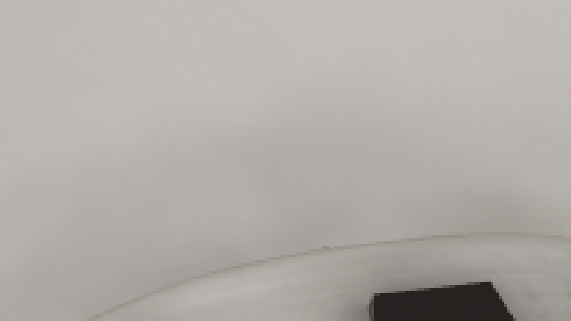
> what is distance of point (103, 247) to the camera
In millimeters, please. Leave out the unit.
293
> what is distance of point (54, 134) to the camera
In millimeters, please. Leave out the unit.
241
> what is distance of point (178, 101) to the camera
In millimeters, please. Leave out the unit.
236
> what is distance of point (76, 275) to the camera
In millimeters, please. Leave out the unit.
305
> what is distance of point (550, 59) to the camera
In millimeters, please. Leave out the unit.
244
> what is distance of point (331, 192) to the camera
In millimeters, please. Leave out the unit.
285
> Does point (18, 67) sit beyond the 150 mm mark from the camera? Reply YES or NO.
YES
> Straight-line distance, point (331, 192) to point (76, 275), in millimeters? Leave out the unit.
106
